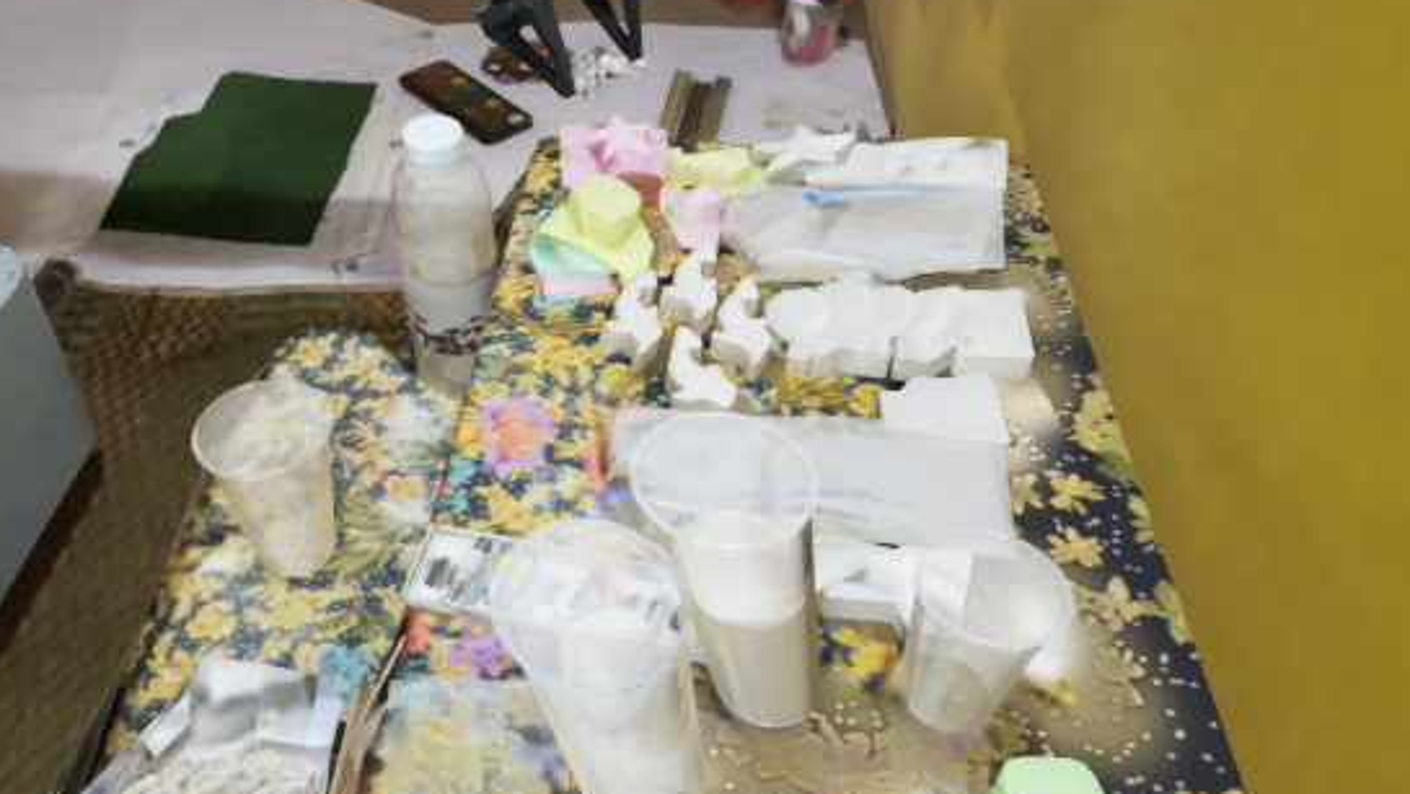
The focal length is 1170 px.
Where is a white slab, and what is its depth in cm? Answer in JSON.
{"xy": [927, 166], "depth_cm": 86.9}
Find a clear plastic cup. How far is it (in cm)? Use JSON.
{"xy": [265, 477], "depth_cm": 67.6}
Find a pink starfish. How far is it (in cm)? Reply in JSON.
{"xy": [578, 146], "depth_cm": 90.8}
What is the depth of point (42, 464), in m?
0.94
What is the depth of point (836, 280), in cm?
78.9
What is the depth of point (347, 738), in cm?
57.7
